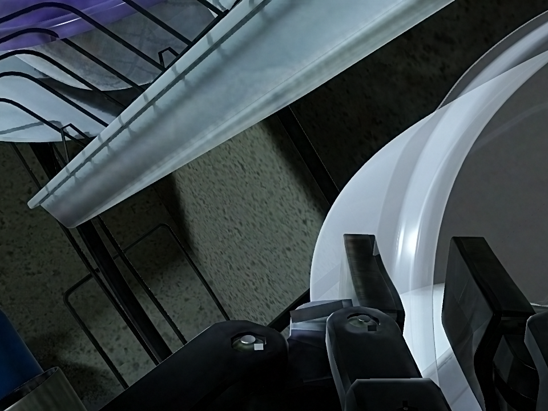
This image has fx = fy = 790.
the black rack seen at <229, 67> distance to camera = 0.25 meters.
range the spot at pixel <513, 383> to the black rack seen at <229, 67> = 0.15 meters.
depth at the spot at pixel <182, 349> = 0.12 meters.
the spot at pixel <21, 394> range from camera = 0.59 meters.
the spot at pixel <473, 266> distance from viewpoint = 0.15 meters.
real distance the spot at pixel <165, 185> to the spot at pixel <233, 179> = 0.16 meters.
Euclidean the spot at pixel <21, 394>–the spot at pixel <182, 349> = 0.52 meters.
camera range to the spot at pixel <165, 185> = 0.90 meters.
